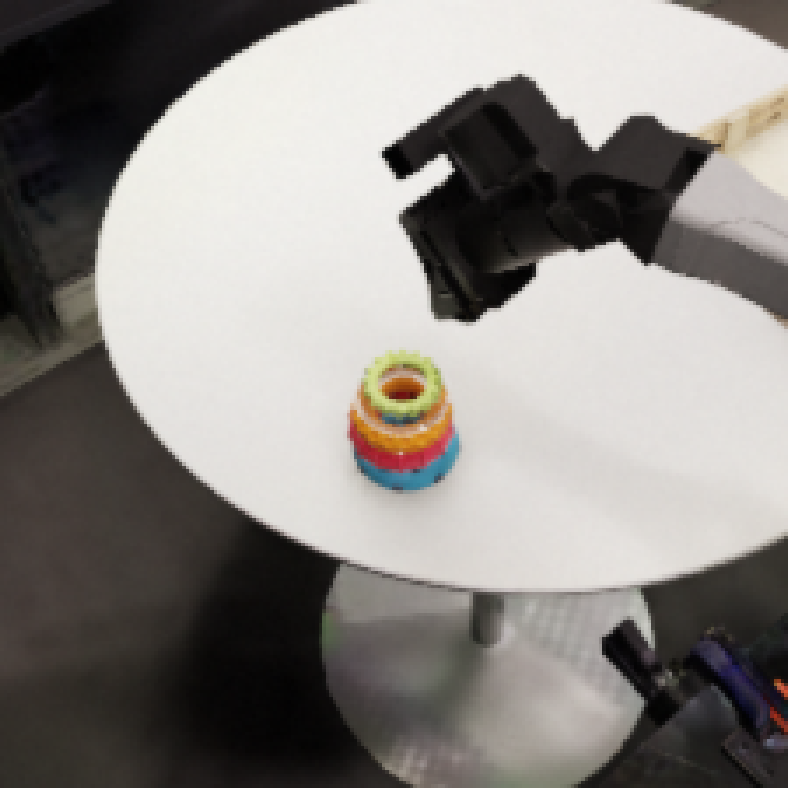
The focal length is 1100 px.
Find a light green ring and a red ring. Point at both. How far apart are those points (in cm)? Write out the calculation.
Light green ring: pixel (422, 401), depth ~ 91.4 cm
Red ring: pixel (376, 457), depth ~ 95.2 cm
Offset in the image plane ~ 6.4 cm
Depth offset = 95.2 - 91.4 = 3.8 cm
Straight-line distance = sqrt(offset in the image plane**2 + depth offset**2) = sqrt(6.4**2 + 3.8**2) = 7.4 cm
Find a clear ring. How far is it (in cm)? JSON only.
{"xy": [390, 429], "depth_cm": 91.9}
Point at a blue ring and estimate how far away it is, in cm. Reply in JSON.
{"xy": [425, 481], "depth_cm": 96.8}
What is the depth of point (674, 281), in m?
1.133
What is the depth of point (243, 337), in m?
1.118
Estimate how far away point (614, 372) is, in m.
1.060
